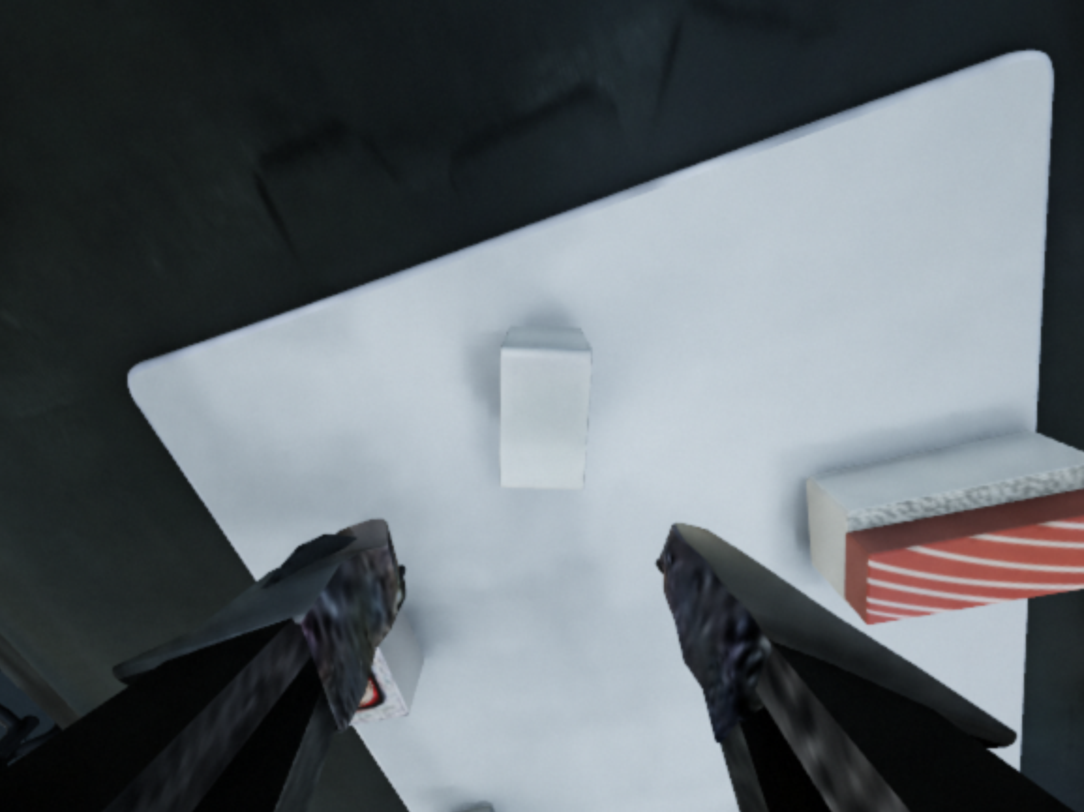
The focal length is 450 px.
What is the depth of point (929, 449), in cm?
14.7
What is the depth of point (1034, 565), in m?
0.121
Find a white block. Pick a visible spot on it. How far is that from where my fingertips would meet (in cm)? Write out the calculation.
Where the fingertips would meet: pixel (531, 542), depth: about 8.6 cm
White block: pixel (559, 413), depth: about 10.2 cm
Forward = object depth - fingertip depth = 10.2 - 8.6 = 1.6 cm
Right of the fingertips: about 0.6 cm
Down from the fingertips: about -2.4 cm
Distance = sqrt(forward^2 + right^2 + down^2) = sqrt(1.6^2 + 0.6^2 + (-2.4)^2) = 2.9 cm
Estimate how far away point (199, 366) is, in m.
0.139
